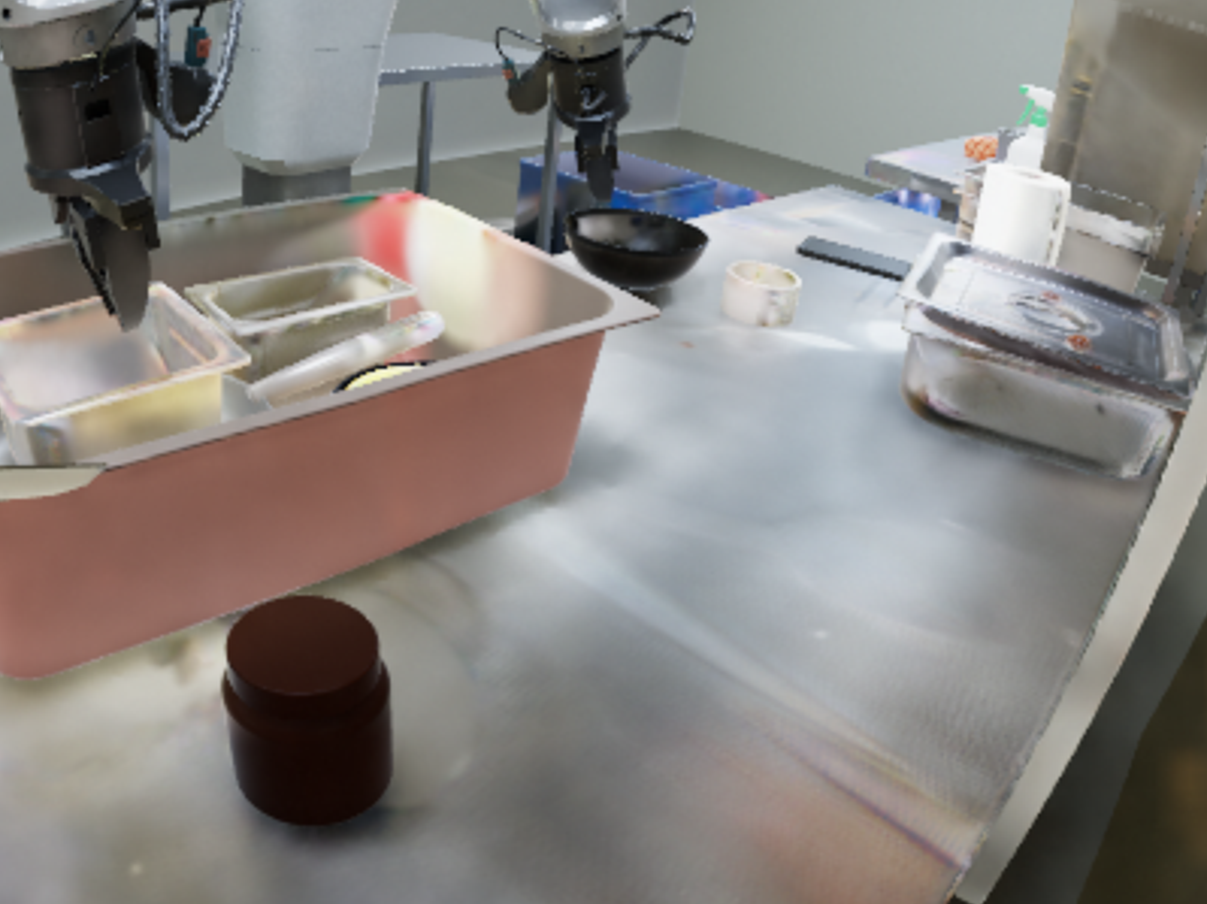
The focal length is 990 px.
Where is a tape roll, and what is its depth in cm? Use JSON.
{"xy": [760, 306], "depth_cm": 110.3}
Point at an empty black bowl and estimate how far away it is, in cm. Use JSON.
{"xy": [636, 240], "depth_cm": 123.0}
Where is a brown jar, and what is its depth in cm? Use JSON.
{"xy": [340, 699], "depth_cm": 41.6}
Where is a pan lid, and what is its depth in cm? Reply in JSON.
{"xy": [1008, 309], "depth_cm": 97.4}
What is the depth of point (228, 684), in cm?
42.9
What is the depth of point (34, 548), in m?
0.442
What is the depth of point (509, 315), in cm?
80.2
